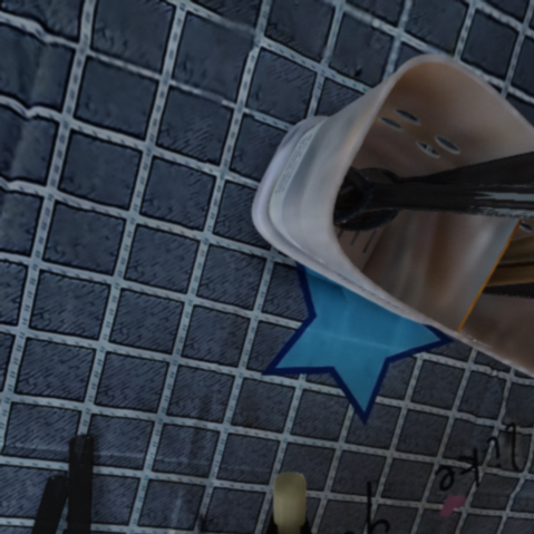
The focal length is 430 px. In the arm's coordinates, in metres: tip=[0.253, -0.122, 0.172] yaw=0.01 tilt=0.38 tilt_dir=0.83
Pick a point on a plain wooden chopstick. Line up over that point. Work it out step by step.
Plain wooden chopstick: at (515, 273)
Where the gripper would land: (217, 332)
Offset right in the picture ≈ 0.136 m
Offset up in the picture ≈ 0.047 m
Picture right, in the arm's axes = (cos(yaw), sin(yaw)) = (cos(0.01), sin(0.01)) = (1.000, 0.010)
Picture up, in the arm's axes = (-sin(yaw), cos(yaw)) = (-0.010, 1.000)
Move = offset right · picture right + offset up · picture up = 0.136 · (1.000, 0.010) + 0.047 · (-0.010, 1.000) = (0.136, 0.048) m
Target = tip + move = (0.253, -0.122) + (0.136, 0.048) = (0.389, -0.074) m
Distance to move = √(0.136² + 0.048²) = 0.144 m
Lined up already (within 0.02 m)? 0.144 ≥ 0.02, so no
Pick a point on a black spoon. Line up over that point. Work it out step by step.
Black spoon: at (498, 195)
Where the gripper would land: (217, 332)
Offset right in the picture ≈ 0.105 m
Offset up in the picture ≈ 0.084 m
Picture right, in the arm's axes = (cos(yaw), sin(yaw)) = (cos(0.01), sin(0.01)) = (1.000, 0.010)
Picture up, in the arm's axes = (-sin(yaw), cos(yaw)) = (-0.010, 1.000)
Move = offset right · picture right + offset up · picture up = 0.105 · (1.000, 0.010) + 0.084 · (-0.010, 1.000) = (0.104, 0.085) m
Target = tip + move = (0.253, -0.122) + (0.104, 0.085) = (0.357, -0.037) m
Distance to move = √(0.104² + 0.085²) = 0.134 m
Lined up already (within 0.02 m)? 0.134 ≥ 0.02, so no
